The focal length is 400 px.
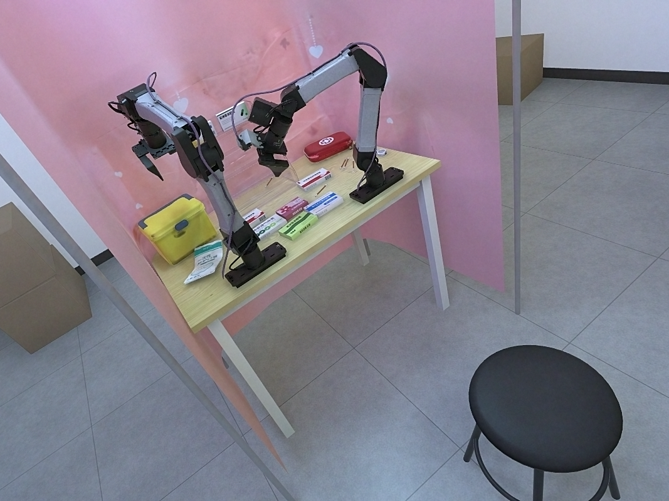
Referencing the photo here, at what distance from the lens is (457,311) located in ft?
6.056

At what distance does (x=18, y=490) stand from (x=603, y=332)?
256.2 cm

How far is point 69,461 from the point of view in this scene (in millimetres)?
1767

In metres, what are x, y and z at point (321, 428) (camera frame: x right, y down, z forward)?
(-0.052, 0.702, 1.583)

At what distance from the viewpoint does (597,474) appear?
1254mm

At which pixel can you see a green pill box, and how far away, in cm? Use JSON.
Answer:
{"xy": [310, 218], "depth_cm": 134.1}

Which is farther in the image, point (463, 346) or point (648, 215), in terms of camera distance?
point (648, 215)

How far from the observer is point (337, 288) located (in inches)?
85.44

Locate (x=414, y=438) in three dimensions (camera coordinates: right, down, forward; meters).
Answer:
(0.283, 0.675, 1.467)

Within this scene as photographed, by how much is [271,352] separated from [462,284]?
974 mm

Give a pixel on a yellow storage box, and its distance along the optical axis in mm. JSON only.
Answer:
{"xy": [185, 230], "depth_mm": 1381}

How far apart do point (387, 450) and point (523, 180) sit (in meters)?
1.770

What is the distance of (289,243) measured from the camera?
4.268ft

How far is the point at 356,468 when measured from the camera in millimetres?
1435

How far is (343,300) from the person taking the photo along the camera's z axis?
82.12 inches

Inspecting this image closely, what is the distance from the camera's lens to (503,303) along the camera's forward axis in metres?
1.815

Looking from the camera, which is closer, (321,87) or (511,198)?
(321,87)

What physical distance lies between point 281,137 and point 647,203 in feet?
6.107

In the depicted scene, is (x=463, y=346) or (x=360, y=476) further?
(x=463, y=346)
